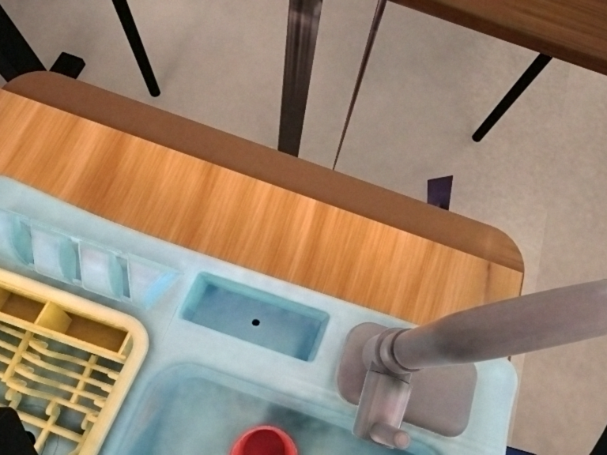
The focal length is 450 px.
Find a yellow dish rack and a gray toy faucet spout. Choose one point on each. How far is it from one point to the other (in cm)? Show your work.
Yellow dish rack: at (32, 309), depth ≈ 31.2 cm
Gray toy faucet spout: at (511, 333), depth ≈ 15.0 cm
Offset across the image ≈ 26.8 cm
Depth offset = 31.2 - 15.0 = 16.2 cm
Straight-line distance = √(offset across the image² + depth offset²) = √(26.8² + 16.2²) = 31.3 cm
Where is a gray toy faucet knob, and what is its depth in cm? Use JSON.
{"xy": [384, 413], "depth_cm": 23.6}
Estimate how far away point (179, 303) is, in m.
0.292
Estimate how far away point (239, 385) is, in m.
0.305
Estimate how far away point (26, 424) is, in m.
0.308
